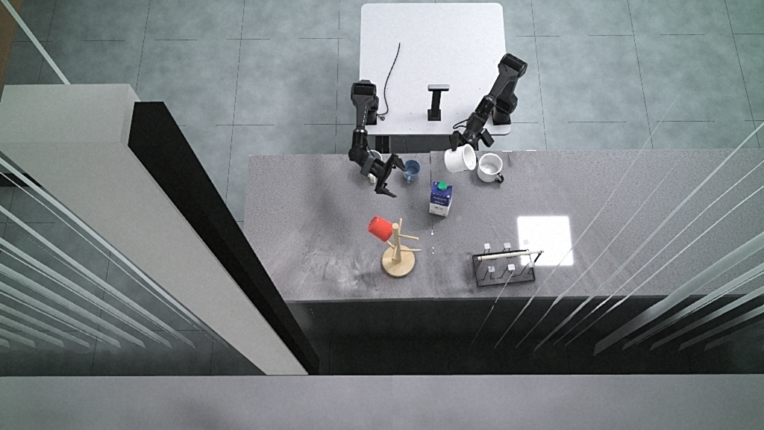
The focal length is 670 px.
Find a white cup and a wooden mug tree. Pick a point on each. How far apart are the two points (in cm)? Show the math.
White cup: pixel (456, 163), depth ≈ 246.2 cm
Wooden mug tree: pixel (401, 260), depth ≈ 261.9 cm
Offset across the image ≈ 41.9 cm
Depth offset = 261.9 - 246.2 = 15.7 cm
Distance = sqrt(offset across the image^2 + depth offset^2) = sqrt(41.9^2 + 15.7^2) = 44.7 cm
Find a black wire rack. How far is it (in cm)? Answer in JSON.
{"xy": [490, 257], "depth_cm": 246.3}
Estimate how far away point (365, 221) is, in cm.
271.5
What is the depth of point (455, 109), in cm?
301.3
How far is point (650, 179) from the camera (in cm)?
276.3
